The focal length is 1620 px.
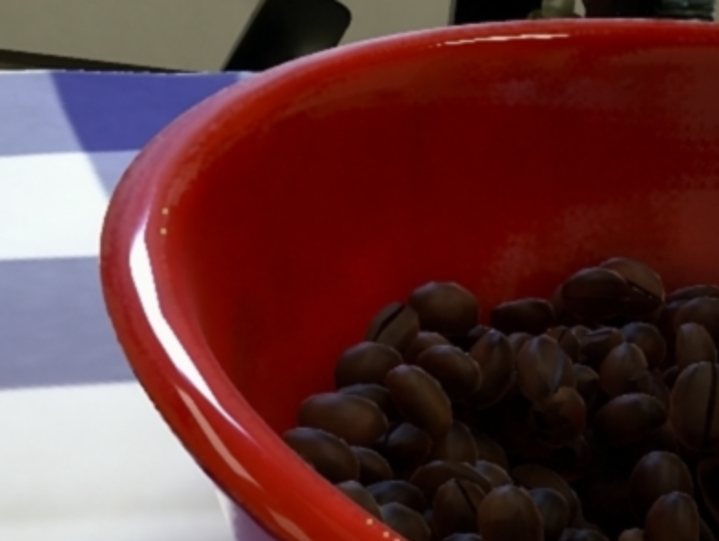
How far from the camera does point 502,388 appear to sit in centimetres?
19.6

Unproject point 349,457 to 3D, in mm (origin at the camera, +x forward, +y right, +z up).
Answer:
(175, -1, -20)

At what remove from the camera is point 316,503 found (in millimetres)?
109

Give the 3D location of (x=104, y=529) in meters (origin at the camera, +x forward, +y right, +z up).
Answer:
(0.199, -0.031, -0.032)

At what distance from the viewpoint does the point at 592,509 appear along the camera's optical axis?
0.648ft

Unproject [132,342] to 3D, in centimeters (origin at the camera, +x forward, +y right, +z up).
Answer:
(12.8, -1.8, -0.6)

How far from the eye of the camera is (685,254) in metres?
0.23

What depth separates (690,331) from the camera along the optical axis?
20.7cm

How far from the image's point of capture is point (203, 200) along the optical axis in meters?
0.16

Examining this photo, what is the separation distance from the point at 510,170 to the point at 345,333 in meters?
0.04

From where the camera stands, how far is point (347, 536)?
106 millimetres

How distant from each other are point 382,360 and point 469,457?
16 millimetres

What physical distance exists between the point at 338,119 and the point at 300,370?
31 mm

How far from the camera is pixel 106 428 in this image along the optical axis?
22.0 centimetres

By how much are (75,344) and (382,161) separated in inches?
2.54

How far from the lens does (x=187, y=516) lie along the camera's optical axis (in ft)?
0.67
